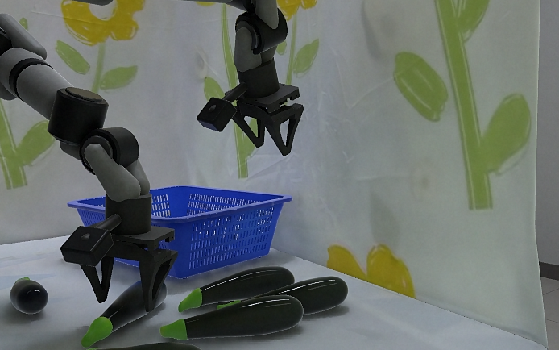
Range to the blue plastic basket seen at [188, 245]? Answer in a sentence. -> The distance from the camera to the blue plastic basket seen at [188, 245] is 96.9 centimetres.
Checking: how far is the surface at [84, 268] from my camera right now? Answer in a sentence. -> Seen from the camera, the surface at [84, 268] lies at a depth of 77.4 centimetres.
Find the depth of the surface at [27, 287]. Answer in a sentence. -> The z-distance from the camera to the surface at [27, 287] is 83.8 centimetres.
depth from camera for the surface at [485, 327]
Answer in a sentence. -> The camera is separated from the surface at [485, 327] by 72.9 centimetres.
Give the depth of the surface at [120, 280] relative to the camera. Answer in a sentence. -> The camera's distance to the surface at [120, 280] comes out to 101.1 centimetres.
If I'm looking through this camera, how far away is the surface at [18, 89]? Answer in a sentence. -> The camera depth at the surface at [18, 89] is 85.5 centimetres.
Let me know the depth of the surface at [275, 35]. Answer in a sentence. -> The estimated depth of the surface at [275, 35] from the camera is 82.7 centimetres.
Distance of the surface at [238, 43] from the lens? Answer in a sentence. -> The surface at [238, 43] is at a depth of 82.6 centimetres.
